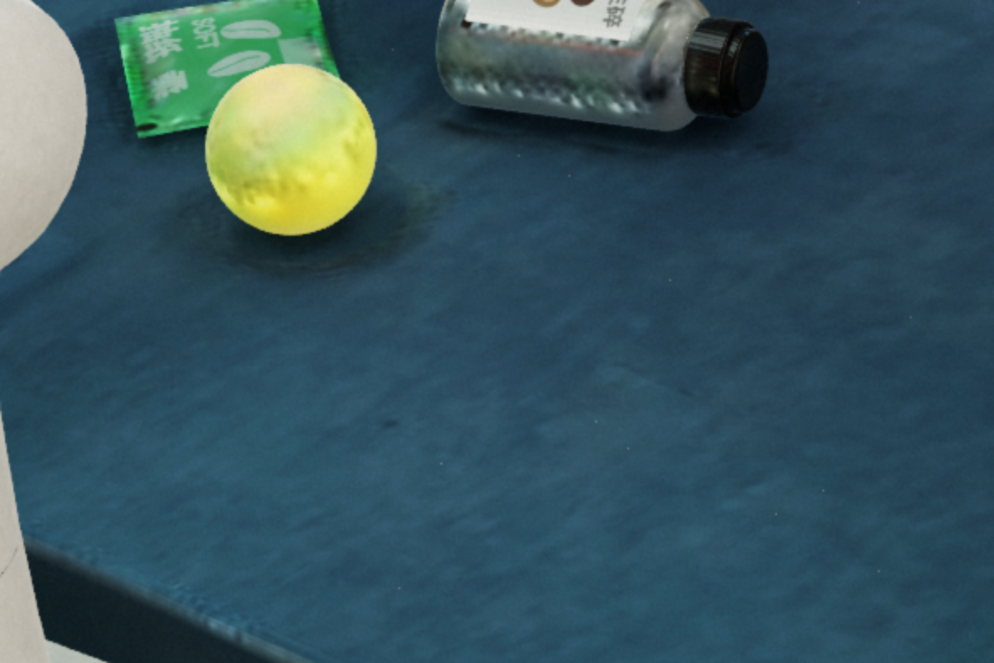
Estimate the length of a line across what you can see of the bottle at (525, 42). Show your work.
True span ≈ 10.6 cm
Edge pixels: (437, 31), (684, 62)
Span in the image = √((684 − 437)² + (62 − 31)²) = 249 px
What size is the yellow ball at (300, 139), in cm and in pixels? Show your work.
True span ≈ 6.7 cm
Edge pixels: (230, 210), (351, 89)
Span in the image = √((351 − 230)² + (210 − 89)²) = 171 px
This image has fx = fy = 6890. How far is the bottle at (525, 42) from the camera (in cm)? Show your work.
Distance = focal length × true span / span in the image = 6890 × 10.6 / 249 = 293.3 cm
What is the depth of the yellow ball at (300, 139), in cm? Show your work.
Distance = focal length × true span / span in the image = 6890 × 6.7 / 171 = 270.0 cm
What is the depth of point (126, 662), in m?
2.596
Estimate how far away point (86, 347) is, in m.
2.696
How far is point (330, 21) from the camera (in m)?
2.894
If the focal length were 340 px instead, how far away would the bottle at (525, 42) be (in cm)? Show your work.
Distance = focal length × true span / span in the image = 340 × 10.6 / 249 = 14.5 cm
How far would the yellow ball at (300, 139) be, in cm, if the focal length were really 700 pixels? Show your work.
Distance = focal length × true span / span in the image = 700 × 6.7 / 171 = 27.4 cm
